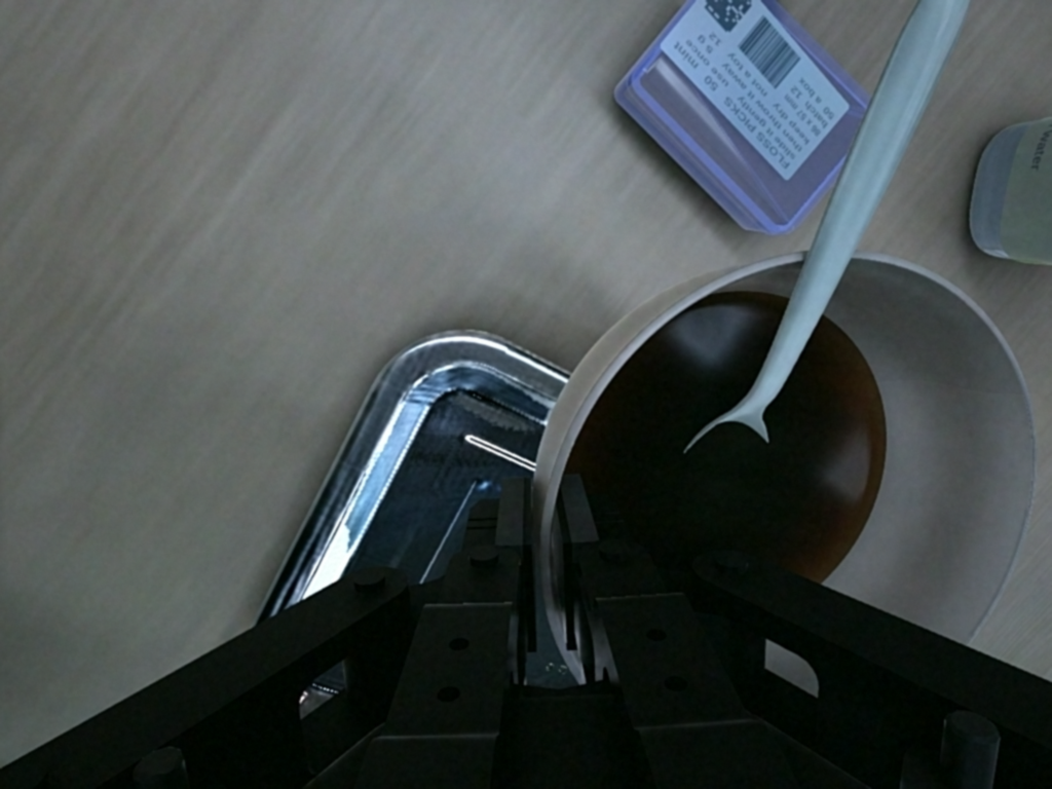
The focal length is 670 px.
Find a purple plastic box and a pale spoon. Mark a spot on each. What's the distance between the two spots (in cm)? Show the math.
Purple plastic box: pixel (799, 118), depth ≈ 22.9 cm
Pale spoon: pixel (936, 41), depth ≈ 10.0 cm
Gap in the image plane ≈ 5.3 cm
Depth gap = 22.9 − 10.0 = 12.9 cm
Straight-line distance = √(gap in the image plane² + depth gap²) = √(5.3² + 12.9²) = 13.9 cm
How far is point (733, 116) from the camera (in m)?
0.22
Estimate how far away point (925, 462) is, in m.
0.18
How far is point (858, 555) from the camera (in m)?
0.19
